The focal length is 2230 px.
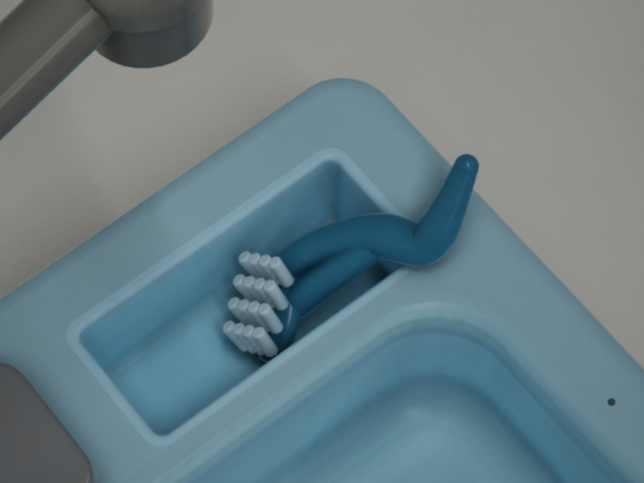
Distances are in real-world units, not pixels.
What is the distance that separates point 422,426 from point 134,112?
167mm

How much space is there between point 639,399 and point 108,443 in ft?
0.474

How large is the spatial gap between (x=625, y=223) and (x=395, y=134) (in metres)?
0.125

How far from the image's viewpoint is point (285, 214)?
648 millimetres

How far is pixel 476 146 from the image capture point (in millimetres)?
751

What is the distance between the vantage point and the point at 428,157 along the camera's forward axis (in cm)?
63.9

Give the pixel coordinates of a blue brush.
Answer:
(272, 299)

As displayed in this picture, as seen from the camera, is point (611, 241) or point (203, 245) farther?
point (611, 241)

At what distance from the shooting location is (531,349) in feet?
2.008

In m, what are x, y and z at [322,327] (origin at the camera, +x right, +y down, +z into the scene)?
(0.000, 0.024, 0.616)

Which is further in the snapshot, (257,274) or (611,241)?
(611,241)

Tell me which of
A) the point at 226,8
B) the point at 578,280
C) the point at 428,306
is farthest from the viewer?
the point at 226,8

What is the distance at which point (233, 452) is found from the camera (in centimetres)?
61.2

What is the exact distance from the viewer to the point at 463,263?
0.624 m

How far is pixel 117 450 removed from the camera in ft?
1.973

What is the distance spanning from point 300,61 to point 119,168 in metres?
0.074

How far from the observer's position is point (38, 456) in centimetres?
58.4

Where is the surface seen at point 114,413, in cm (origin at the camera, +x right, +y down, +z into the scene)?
(-5.7, 4.7, 60.6)
